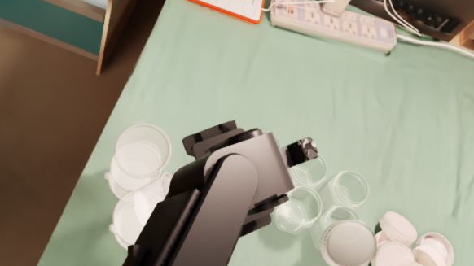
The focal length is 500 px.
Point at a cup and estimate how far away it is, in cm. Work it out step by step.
Position in the image: (151, 150)
Endpoints: (122, 170), (163, 130)
Size in the image = √((163 - 122)² + (170 - 130)²) = 57 px
Actual size ≈ 7.4 cm
Depth = focal length · actual size / size in the image = 500 · 7.4 / 57 = 64.9 cm
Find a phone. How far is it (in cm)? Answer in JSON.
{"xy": [227, 1], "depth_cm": 96.2}
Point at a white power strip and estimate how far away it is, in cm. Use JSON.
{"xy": [344, 29], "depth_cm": 96.2}
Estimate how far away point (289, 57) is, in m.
0.937
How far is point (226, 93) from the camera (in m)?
0.868
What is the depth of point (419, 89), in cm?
96.9
